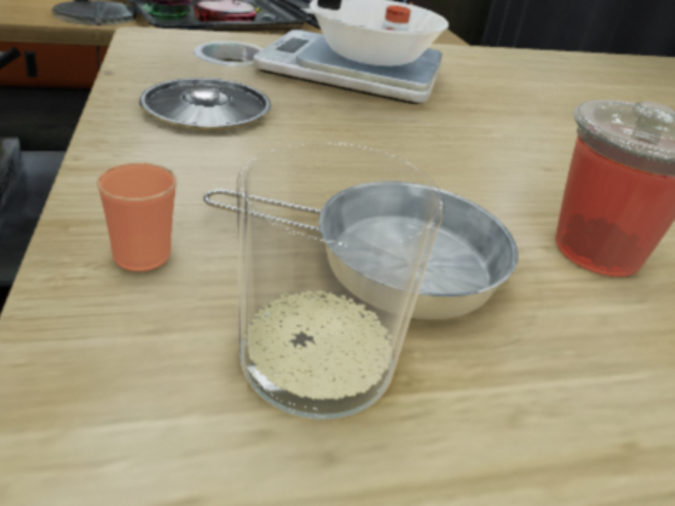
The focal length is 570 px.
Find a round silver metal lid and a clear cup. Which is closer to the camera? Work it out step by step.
Round silver metal lid: at (194, 110), depth ≈ 51.3 cm
Clear cup: at (346, 327), depth ≈ 22.4 cm
Compare the depths: 22.4 < 51.3
Closer to the camera: clear cup
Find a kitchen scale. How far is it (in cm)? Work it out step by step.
Pixel: (392, 81)
Endpoints: (256, 52), (435, 78)
Size in pixels = √((435 - 256)² + (78 - 52)²) = 181 px
True size ≈ 20.3 cm
Distance = focal length × true size / size in pixels = 570 × 20.3 / 181 = 63.9 cm
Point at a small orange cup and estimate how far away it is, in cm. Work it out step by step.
Pixel: (124, 191)
Endpoints: (136, 162), (136, 270)
Size in pixels = 270 - 162 = 108 px
True size ≈ 6.2 cm
Distance = focal length × true size / size in pixels = 570 × 6.2 / 108 = 32.7 cm
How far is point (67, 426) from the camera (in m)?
0.239
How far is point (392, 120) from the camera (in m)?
0.571
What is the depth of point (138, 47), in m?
0.679
